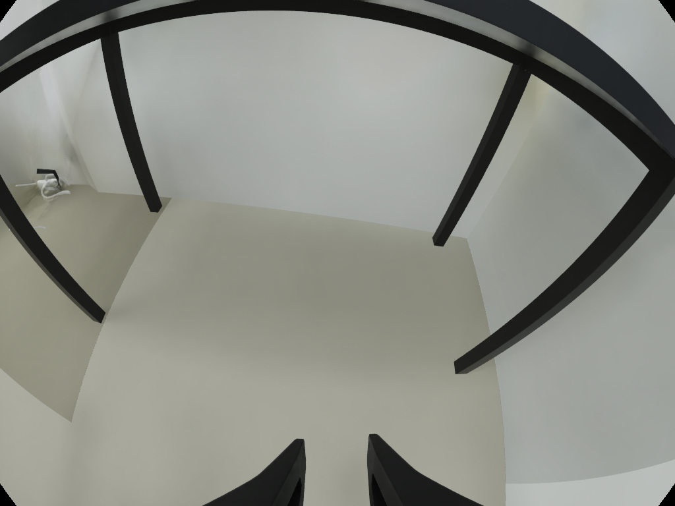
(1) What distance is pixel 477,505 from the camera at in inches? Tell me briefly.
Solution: I'd say 1.3 inches.
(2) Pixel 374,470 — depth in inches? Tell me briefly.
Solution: I'd estimate 2.6 inches.
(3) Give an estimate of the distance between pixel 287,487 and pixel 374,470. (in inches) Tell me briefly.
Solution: The distance is about 1.1 inches.
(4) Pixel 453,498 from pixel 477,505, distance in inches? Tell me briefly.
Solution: approx 0.2 inches
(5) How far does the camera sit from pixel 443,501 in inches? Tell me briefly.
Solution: Somewhere near 1.4 inches.
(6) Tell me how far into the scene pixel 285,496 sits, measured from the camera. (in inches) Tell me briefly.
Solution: Looks like 1.9 inches.
